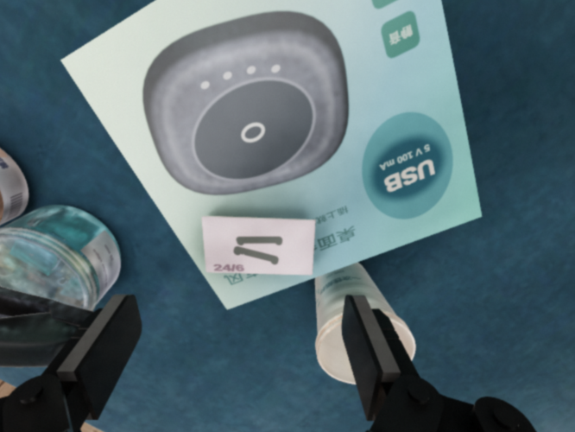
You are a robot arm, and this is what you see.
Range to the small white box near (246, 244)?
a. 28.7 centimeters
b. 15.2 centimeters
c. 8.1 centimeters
b. 15.2 centimeters
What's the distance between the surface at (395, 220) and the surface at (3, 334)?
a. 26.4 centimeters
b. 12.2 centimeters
a. 26.4 centimeters
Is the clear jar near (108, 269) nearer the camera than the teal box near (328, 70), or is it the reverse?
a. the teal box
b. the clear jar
a. the teal box
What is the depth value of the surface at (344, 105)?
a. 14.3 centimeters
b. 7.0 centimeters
a. 14.3 centimeters
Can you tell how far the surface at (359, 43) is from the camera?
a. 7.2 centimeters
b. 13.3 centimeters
b. 13.3 centimeters
